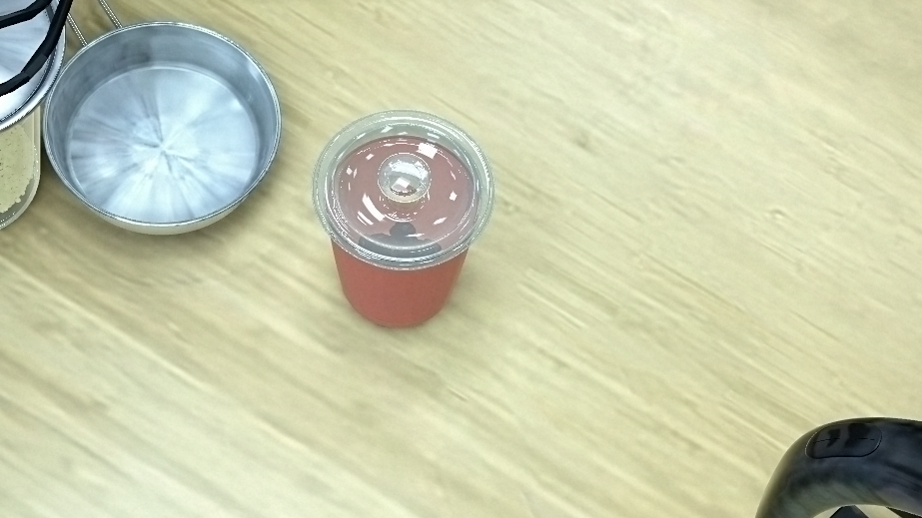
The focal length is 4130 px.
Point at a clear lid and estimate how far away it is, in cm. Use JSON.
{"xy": [407, 197], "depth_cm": 199.1}
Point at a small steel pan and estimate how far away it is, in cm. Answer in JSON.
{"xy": [193, 110], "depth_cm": 212.9}
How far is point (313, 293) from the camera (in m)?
2.08
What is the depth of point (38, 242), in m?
2.09
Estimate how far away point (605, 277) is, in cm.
209.8
